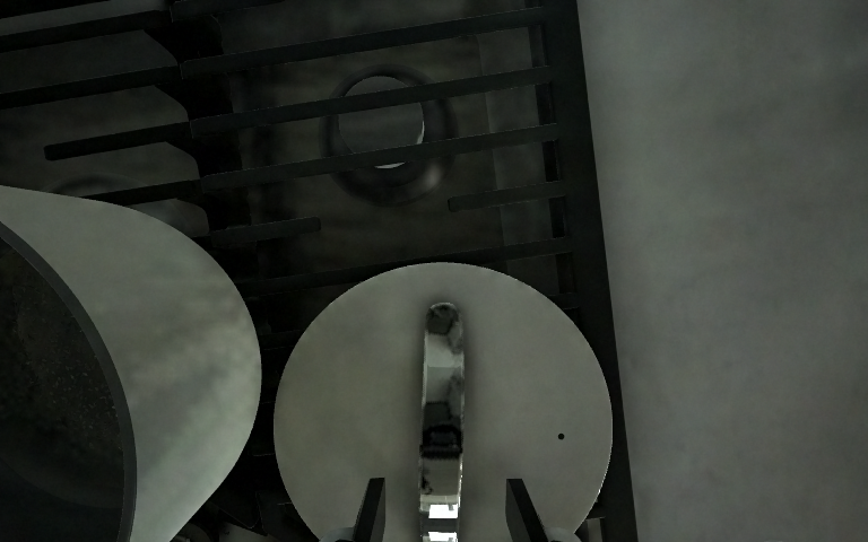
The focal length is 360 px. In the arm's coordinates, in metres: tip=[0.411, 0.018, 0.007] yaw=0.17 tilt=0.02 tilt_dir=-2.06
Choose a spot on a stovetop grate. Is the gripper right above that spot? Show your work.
Stovetop grate: at (171, 132)
Where the gripper would land: (444, 469)
Error right in the image: about -0.168 m
Error up in the image: about 0.184 m
Image right, in the arm's axes = (cos(yaw), sin(yaw)) = (cos(0.17), sin(0.17)) = (0.986, 0.169)
Image up, in the arm's axes = (-sin(yaw), cos(yaw)) = (-0.169, 0.986)
Move = error right * image right + error up * image up = -0.168 * (0.986, 0.169) + 0.184 * (-0.169, 0.986) = (-0.197, 0.153) m
Goal = tip + move = (0.411, 0.018) + (-0.197, 0.153) = (0.214, 0.171) m
Distance to move = sqrt((-0.197)^2 + 0.153^2) = 0.249 m
Lined up (within 0.02 m)? 0.249 >= 0.02, so no
